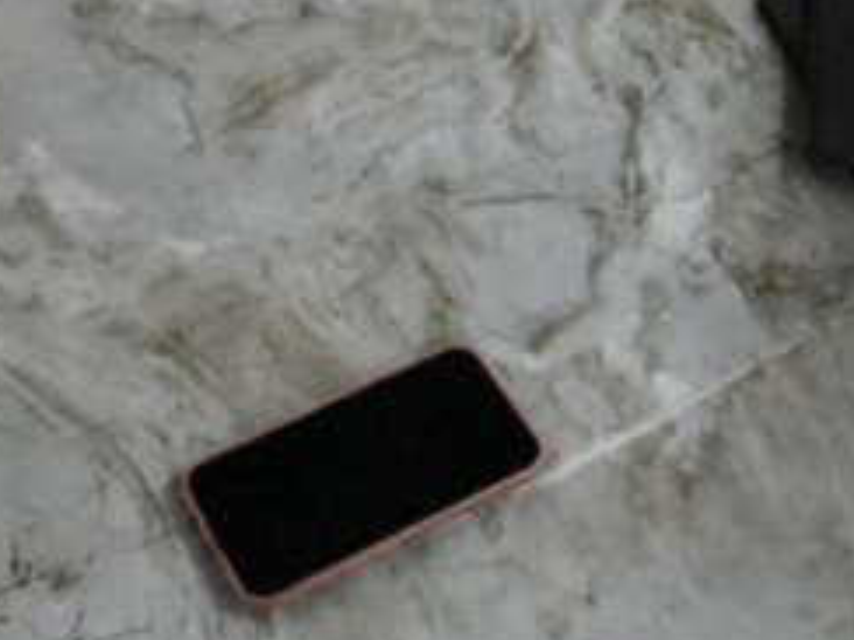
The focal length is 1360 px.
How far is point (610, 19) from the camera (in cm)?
75.1
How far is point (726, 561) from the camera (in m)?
0.578
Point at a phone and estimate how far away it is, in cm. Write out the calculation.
Position in the image: (418, 473)
Opposite edges: (213, 541), (504, 395)
Span in the image = sqrt((504 - 213)**2 + (541 - 395)**2) = 326 px
Actual span ~ 14.6 cm
Depth = focal length * actual span / span in the image = 1360 * 14.6 / 326 = 60.9 cm
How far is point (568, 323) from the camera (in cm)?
64.2
